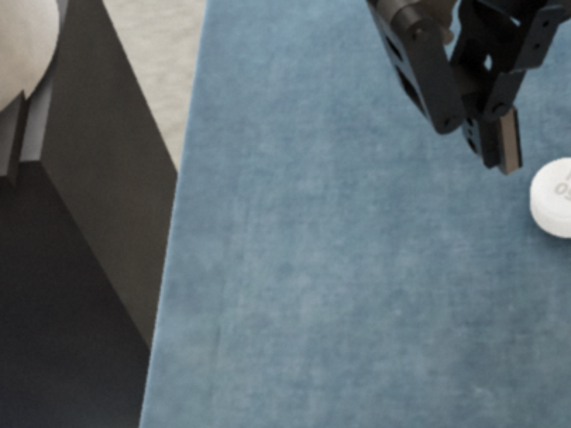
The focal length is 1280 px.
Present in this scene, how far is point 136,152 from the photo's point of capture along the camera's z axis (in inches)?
29.58

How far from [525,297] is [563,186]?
4.9cm

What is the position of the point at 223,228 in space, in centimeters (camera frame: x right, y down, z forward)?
(-2.7, 0.6, 55.3)

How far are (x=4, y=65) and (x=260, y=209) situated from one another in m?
0.144

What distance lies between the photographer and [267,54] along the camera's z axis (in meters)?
0.604

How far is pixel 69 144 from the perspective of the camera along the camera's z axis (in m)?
0.639

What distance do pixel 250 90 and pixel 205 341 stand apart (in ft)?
0.429

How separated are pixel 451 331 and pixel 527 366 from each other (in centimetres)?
3.3

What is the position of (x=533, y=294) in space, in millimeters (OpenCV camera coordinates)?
(98, 32, 507)

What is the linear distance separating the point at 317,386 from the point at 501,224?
102 millimetres

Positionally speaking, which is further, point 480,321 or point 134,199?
point 134,199

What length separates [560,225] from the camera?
513 mm

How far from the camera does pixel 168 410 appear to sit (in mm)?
509

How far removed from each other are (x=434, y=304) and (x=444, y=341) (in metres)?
0.017

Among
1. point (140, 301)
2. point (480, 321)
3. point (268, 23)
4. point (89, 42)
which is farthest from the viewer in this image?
point (140, 301)

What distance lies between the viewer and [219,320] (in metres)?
0.528

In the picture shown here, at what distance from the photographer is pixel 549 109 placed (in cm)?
55.6

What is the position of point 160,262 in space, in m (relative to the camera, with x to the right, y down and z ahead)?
(-0.077, 0.030, 0.785)

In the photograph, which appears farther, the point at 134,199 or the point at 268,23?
the point at 134,199

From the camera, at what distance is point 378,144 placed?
1.846 feet

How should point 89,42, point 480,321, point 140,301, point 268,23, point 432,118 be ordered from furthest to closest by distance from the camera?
1. point 140,301
2. point 89,42
3. point 268,23
4. point 480,321
5. point 432,118

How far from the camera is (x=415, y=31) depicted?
38.7 cm
